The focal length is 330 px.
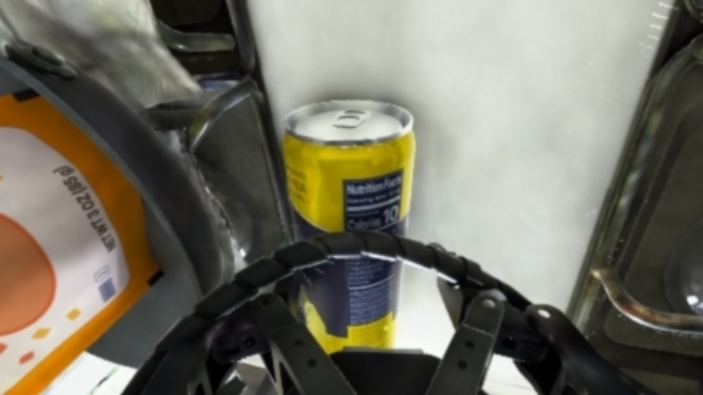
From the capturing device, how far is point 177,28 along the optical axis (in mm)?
202

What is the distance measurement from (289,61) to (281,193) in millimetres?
75

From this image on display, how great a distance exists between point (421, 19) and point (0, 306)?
0.700ft

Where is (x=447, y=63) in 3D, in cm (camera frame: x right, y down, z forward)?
(4.1, -5.7, 14.9)

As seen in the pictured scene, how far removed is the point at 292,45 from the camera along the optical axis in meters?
0.165

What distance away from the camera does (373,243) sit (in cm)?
13.0

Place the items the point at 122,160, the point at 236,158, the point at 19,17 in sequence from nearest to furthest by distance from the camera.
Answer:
the point at 122,160 → the point at 19,17 → the point at 236,158

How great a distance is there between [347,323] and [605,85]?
15.3 cm

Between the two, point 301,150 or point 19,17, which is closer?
point 301,150

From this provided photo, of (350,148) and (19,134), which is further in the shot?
(19,134)

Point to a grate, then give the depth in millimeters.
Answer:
[220,104], 159 millimeters

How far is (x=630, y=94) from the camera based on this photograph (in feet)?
0.447

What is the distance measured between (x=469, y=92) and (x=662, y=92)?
68 mm

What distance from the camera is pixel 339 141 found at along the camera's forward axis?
4.73 inches

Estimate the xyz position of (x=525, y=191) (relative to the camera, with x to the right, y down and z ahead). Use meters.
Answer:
(0.085, -0.002, 0.166)

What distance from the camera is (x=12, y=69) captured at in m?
0.112

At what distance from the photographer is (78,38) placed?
0.152 metres

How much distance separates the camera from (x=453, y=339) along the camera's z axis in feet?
0.344
